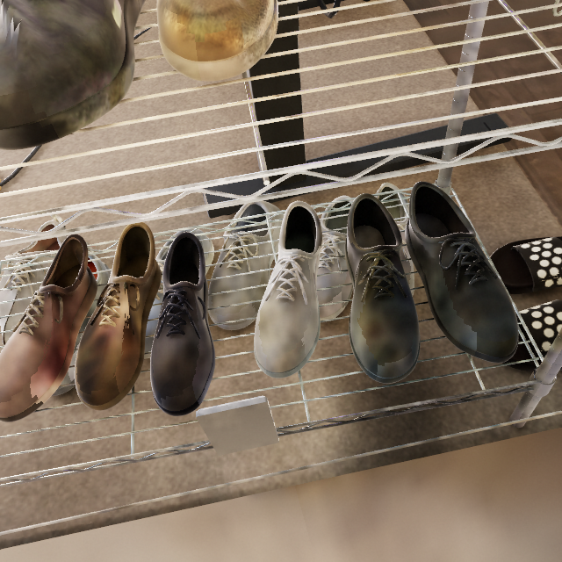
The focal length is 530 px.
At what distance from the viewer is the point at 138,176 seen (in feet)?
4.173

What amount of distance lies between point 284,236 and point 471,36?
0.375 meters

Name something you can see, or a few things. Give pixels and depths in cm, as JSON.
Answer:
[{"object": "pale grey shoe", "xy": [284, 304], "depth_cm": 73.2}, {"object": "dark trainer", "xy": [457, 264], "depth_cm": 72.6}, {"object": "wire shoe rack", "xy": [534, 391], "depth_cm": 72.0}, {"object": "brown shoe", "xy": [61, 314], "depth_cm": 75.4}, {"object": "dark shoe", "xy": [185, 310], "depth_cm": 71.9}]

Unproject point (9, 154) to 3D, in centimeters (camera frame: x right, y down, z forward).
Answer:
(-70.6, -32.7, 137.5)

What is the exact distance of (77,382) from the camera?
0.724m

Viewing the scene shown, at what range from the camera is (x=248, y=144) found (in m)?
1.301

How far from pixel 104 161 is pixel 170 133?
0.592 ft

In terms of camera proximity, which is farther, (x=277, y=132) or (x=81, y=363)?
(x=277, y=132)

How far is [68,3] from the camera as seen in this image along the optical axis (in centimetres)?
39.4

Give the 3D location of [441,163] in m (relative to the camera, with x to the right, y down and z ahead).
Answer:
(0.114, -0.083, 0.375)

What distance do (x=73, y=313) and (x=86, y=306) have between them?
0.033 metres

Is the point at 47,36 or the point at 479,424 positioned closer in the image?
the point at 47,36

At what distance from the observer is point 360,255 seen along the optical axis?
2.469 feet

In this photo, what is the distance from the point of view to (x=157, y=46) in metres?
1.630

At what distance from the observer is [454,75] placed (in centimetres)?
138.9

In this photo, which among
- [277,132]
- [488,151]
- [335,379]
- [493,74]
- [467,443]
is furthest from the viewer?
[493,74]

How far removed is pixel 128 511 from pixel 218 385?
0.236 metres

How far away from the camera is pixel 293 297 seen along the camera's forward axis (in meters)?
0.732
